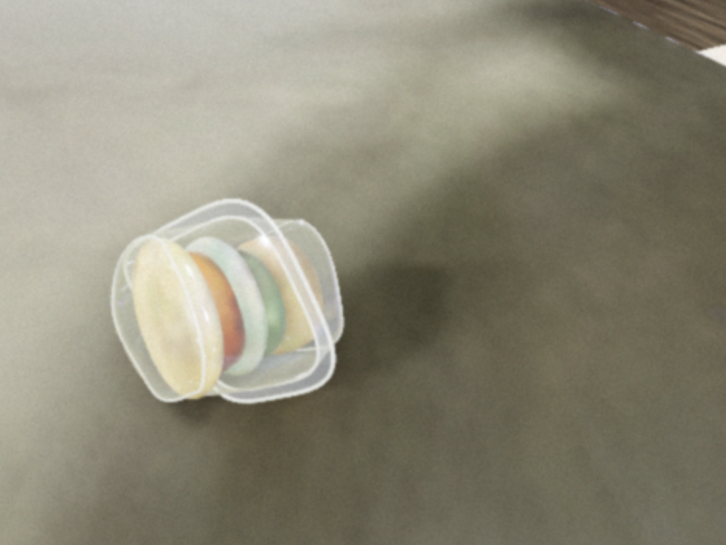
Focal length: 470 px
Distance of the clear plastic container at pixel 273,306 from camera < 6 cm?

no

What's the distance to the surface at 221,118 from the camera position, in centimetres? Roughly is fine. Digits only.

16

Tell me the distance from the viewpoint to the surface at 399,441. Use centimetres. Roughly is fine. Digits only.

9

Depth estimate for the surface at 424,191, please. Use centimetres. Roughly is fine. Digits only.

14

